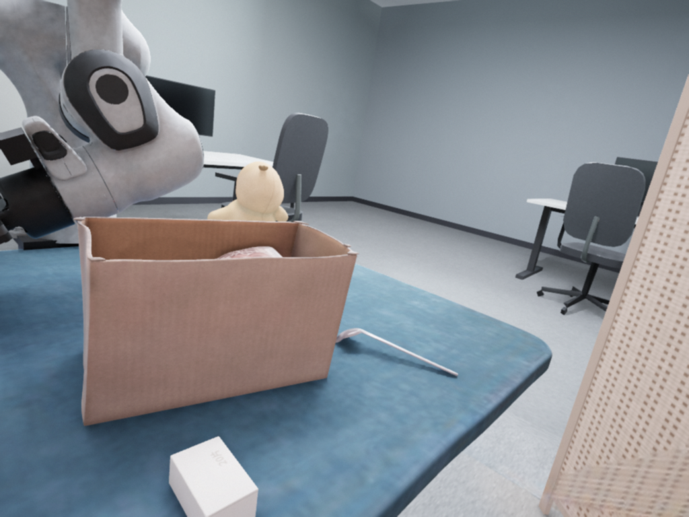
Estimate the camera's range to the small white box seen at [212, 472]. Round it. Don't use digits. twenty-nine centimetres
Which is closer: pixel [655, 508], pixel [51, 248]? pixel [51, 248]
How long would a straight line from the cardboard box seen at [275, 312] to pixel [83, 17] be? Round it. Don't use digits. forty-eight centimetres
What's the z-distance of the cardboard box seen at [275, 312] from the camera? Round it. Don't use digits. thirty-nine centimetres
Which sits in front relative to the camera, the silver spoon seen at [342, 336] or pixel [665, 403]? the silver spoon seen at [342, 336]
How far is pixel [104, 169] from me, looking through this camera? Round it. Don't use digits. forty-nine centimetres
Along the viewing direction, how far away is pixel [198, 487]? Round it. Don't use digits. twenty-seven centimetres
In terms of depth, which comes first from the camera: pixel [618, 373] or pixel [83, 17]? pixel [83, 17]
